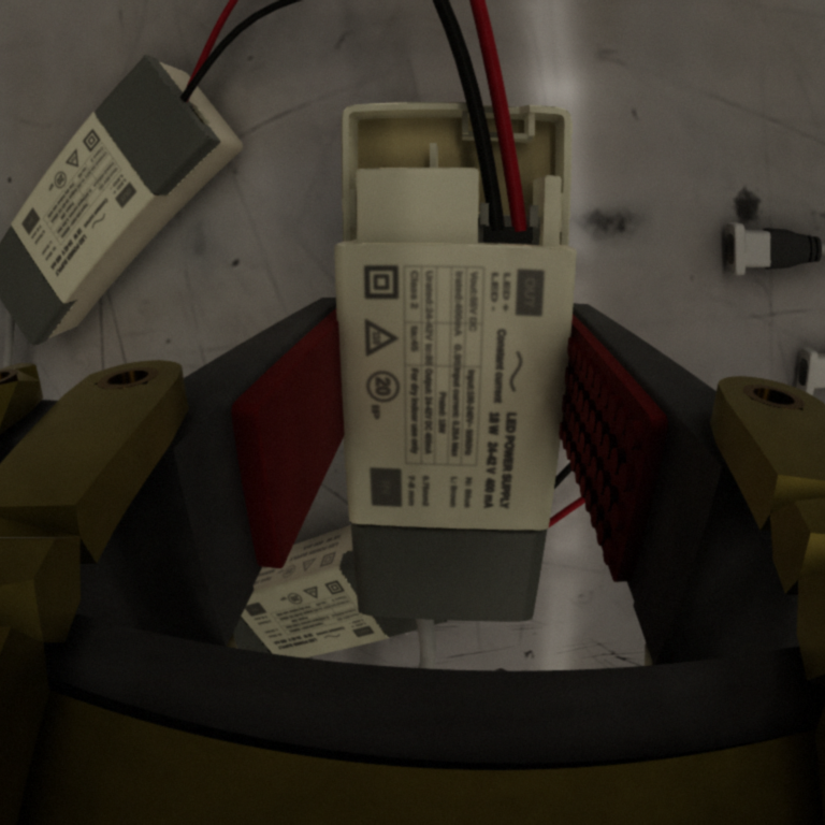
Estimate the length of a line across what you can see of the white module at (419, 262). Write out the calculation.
True size ≈ 3.9 cm
Edges: (335, 261), (575, 266)
Size in pixels = √((575 - 335)² + (266 - 261)²) = 240 px
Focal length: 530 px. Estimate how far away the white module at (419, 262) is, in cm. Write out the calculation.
Distance = focal length · true size / size in pixels = 530 · 3.9 / 240 = 8.6 cm
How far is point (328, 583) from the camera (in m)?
0.185
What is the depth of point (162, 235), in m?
0.169
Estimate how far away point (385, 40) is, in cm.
14.0
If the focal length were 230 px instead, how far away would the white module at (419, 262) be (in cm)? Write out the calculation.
Distance = focal length · true size / size in pixels = 230 · 3.9 / 240 = 3.7 cm
